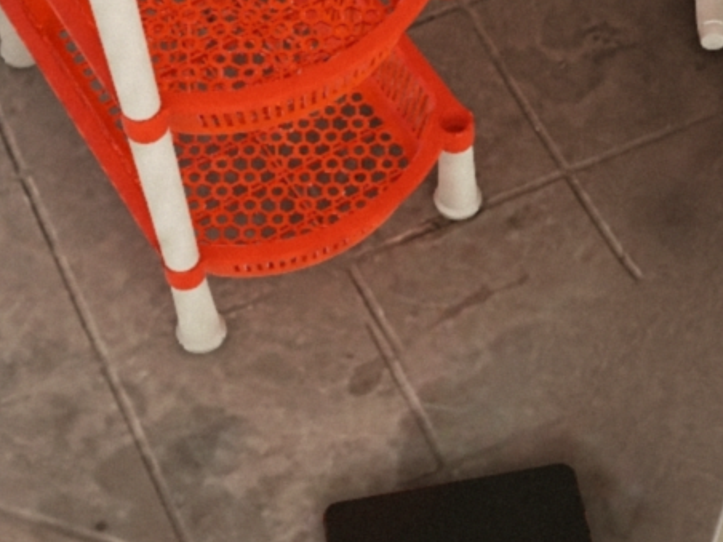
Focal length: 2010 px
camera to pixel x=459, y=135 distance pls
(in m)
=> 1.31
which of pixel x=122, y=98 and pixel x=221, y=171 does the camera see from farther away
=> pixel x=221, y=171
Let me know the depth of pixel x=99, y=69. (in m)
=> 1.16
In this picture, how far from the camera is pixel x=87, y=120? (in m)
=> 1.34
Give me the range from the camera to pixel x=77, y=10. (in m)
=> 1.18
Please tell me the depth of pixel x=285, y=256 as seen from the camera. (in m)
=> 1.27
